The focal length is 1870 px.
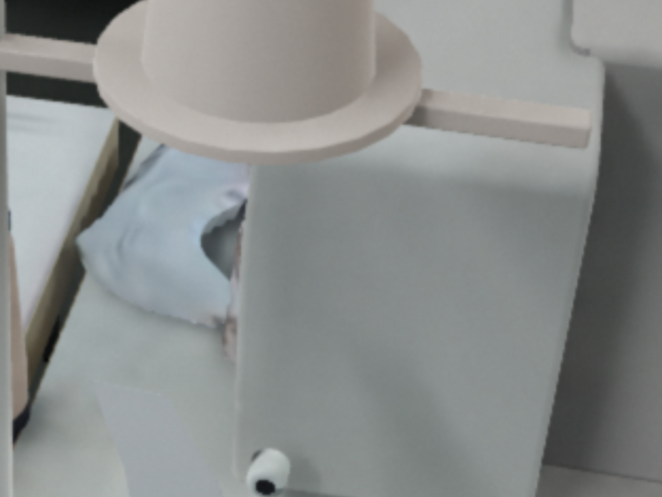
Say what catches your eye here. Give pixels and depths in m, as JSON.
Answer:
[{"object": "white cloth", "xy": [142, 225], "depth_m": 0.949}]

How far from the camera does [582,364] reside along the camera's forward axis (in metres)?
0.81

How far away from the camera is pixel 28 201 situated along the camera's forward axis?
3.228ft

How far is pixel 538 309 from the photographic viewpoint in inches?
28.09

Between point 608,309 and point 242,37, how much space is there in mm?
386

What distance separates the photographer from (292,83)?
0.45 m

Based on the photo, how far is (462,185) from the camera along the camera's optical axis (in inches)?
26.89

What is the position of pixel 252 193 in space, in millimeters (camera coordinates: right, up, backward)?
(-29, 21, -699)

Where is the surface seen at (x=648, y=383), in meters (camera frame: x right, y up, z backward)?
(0.135, -0.058, -0.815)

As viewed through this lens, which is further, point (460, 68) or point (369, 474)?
point (369, 474)

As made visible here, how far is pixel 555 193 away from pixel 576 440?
0.632ft

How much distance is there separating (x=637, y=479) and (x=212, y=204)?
260 millimetres

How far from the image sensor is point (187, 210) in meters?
0.96

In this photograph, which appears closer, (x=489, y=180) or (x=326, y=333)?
(x=489, y=180)

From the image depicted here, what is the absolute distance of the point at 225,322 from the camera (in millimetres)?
906

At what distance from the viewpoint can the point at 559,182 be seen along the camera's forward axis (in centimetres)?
67.8

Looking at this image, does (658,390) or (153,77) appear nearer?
(153,77)

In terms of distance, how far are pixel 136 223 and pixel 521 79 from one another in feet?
0.98
